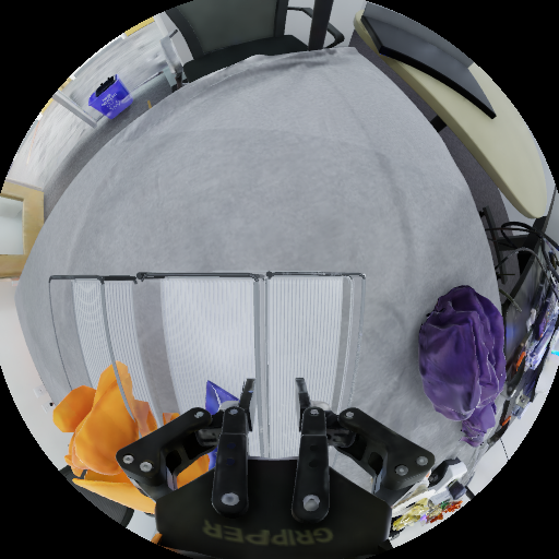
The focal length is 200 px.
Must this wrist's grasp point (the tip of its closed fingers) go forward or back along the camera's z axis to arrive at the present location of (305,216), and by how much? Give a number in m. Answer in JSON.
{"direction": "forward", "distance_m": 0.036}

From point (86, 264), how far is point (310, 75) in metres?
0.38

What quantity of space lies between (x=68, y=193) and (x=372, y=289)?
44.2 centimetres

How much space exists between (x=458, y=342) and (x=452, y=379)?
0.115 ft

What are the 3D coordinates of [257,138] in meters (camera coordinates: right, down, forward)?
(-0.023, -0.143, 0.168)

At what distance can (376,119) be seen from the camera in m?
0.17

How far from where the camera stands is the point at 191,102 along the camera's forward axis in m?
0.16

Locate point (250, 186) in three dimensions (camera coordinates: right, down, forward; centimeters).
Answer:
(-2.7, -8.6, 17.0)

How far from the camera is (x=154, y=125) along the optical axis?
0.523ft

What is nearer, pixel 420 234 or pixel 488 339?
pixel 488 339

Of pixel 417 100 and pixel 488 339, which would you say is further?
pixel 417 100

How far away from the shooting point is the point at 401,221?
0.568ft

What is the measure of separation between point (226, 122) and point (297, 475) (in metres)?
0.27

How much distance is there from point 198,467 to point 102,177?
0.33m

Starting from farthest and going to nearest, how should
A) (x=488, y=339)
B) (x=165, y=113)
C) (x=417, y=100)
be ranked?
(x=417, y=100), (x=165, y=113), (x=488, y=339)

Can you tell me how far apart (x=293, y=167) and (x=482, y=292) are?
296 mm

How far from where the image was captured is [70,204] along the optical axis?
6.60 inches

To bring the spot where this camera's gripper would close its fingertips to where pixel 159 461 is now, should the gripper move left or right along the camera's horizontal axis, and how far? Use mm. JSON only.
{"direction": "left", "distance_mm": 47}

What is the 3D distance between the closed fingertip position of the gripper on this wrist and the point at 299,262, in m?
0.11

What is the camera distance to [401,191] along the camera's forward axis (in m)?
0.17

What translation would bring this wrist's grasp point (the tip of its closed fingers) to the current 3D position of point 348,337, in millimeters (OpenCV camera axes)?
(69, -27, 43)

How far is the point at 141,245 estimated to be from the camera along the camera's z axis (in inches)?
6.82

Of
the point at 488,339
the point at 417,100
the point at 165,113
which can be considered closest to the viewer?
the point at 488,339

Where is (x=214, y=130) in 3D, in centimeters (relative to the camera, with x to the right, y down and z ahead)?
(-7.0, -16.0, 16.7)

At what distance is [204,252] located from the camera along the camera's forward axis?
0.17m

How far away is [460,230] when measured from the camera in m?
0.17
